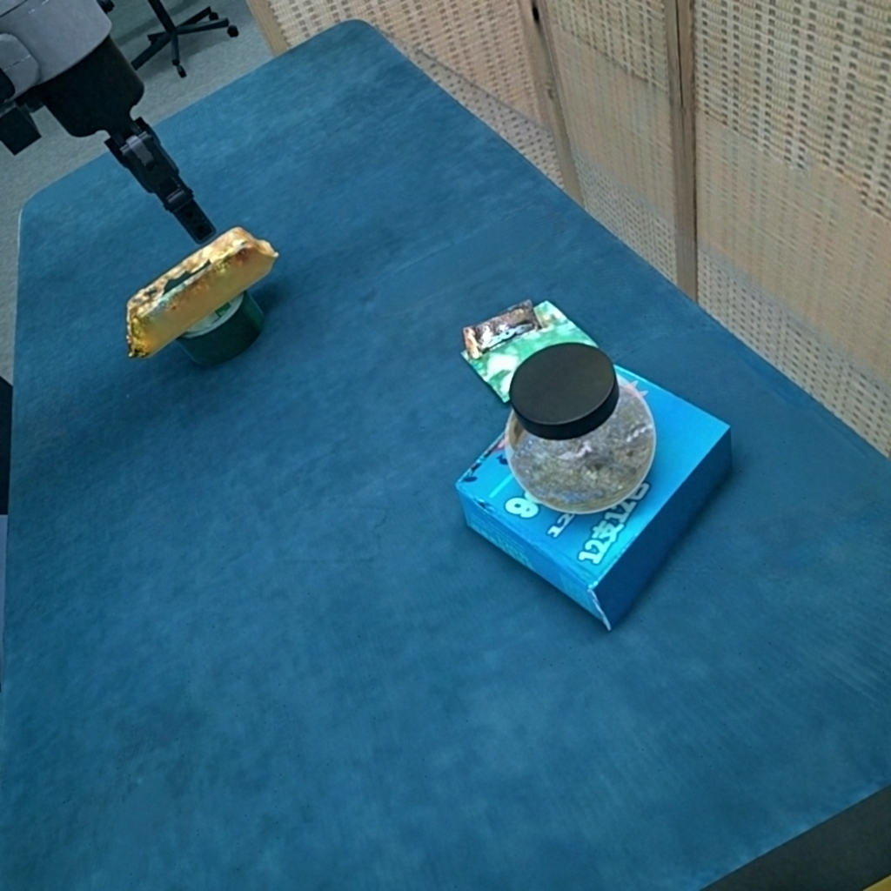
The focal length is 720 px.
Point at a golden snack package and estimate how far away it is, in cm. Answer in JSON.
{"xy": [237, 249], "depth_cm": 78.1}
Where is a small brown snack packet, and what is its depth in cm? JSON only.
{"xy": [520, 315], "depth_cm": 69.6}
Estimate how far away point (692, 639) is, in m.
0.472
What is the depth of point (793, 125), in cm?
86.4
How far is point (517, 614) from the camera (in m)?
0.523
